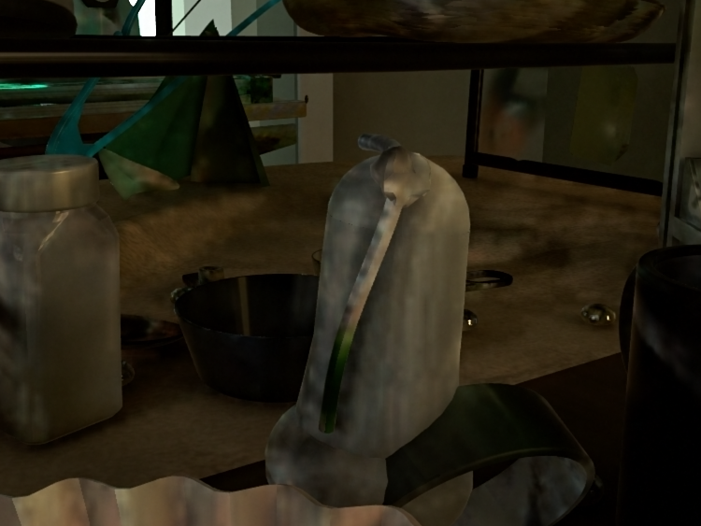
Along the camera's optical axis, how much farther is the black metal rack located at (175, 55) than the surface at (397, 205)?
Approximately 15.0 centimetres
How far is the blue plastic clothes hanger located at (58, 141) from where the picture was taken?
Approximately 60.3 centimetres
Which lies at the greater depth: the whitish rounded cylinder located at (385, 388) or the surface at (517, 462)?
The surface at (517, 462)
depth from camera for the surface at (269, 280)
Approximately 41.7 centimetres
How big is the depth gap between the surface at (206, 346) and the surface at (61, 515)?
Approximately 18.4 centimetres
